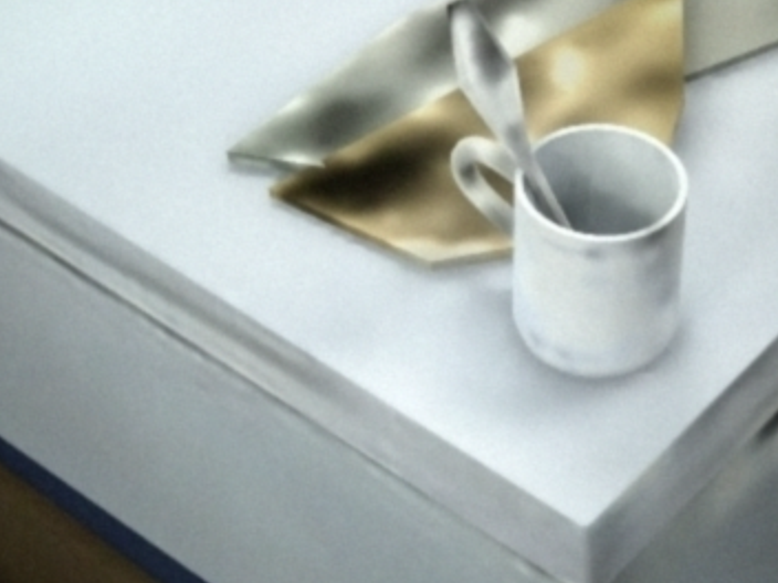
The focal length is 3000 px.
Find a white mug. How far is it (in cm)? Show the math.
Pixel: (617, 204)
Edge pixels: (564, 128), (591, 377)
Apparent size = sqrt((591 - 564)^2 + (377 - 128)^2) = 250 px
Actual size ≈ 10.1 cm
Distance = focal length * actual size / apparent size = 3000 * 10.1 / 250 = 121.2 cm
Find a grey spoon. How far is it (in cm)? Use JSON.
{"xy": [502, 115], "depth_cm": 117.9}
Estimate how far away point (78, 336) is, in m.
1.408
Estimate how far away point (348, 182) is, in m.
1.294
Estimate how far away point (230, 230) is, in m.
1.292
